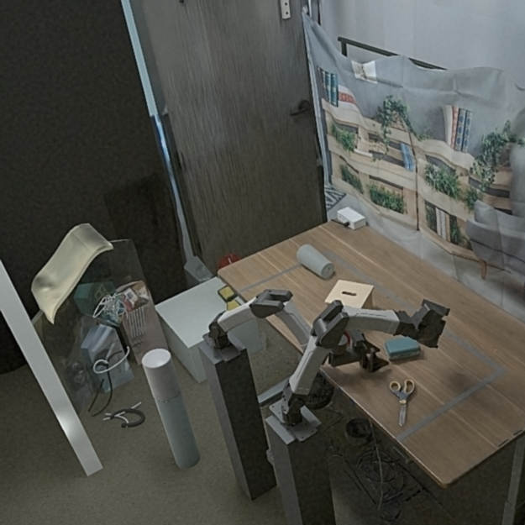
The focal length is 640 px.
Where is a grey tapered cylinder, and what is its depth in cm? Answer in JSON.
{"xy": [322, 265], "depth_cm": 273.0}
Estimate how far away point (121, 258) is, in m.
3.571
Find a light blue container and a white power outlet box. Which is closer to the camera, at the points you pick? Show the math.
Light blue container: at (395, 351), depth ≈ 230.5 cm
White power outlet box: at (343, 216), depth ≈ 307.1 cm
Compare the depths: 230.5 < 307.1
Answer: light blue container
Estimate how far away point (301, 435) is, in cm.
209.1
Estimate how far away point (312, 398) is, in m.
3.328
